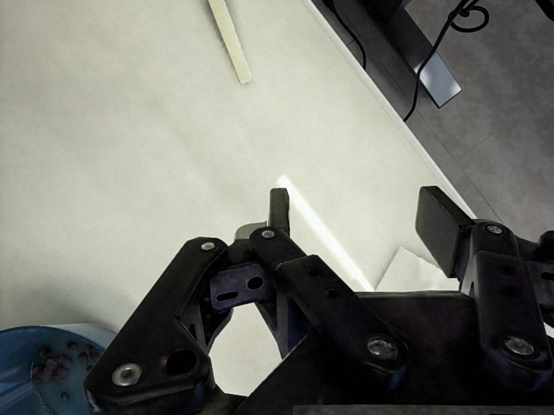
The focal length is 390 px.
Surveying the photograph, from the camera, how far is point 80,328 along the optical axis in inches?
12.71

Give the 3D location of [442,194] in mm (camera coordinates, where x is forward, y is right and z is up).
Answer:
(154, 65, 5)

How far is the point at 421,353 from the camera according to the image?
0.081 metres

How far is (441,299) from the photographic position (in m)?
0.098

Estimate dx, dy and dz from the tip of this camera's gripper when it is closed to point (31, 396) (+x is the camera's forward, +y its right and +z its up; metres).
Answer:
(0.203, -0.269, -0.184)

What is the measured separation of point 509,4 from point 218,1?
1098 mm

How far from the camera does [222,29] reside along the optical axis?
12.15 inches

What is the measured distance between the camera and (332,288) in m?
0.090

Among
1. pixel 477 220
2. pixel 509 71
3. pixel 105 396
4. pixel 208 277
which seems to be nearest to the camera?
pixel 105 396

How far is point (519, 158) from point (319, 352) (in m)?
1.265

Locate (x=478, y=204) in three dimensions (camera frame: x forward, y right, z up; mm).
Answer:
(1158, 599, 10)

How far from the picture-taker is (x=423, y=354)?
8.1 cm

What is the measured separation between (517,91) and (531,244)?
1.194 meters

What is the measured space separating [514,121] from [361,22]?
52.1cm

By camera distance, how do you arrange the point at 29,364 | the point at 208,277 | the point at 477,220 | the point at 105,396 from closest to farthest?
the point at 105,396, the point at 208,277, the point at 477,220, the point at 29,364

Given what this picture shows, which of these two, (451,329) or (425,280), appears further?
(425,280)

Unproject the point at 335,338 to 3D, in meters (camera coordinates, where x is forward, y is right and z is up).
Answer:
(0.078, 0.012, -0.026)

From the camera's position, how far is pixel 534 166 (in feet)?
3.701

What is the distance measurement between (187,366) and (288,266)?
3.5cm

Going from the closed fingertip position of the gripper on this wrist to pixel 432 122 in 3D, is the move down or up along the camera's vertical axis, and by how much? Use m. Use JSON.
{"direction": "up", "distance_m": 0.244}

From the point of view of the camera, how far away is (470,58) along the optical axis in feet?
3.596

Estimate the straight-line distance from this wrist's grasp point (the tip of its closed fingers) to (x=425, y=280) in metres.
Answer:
0.192

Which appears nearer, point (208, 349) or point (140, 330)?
point (140, 330)

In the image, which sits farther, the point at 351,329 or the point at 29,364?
the point at 29,364

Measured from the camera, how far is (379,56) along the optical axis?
1114 millimetres

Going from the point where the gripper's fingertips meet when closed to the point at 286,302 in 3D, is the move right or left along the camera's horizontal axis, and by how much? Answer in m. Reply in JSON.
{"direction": "left", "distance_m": 0.030}

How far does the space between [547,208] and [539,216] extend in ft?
0.102
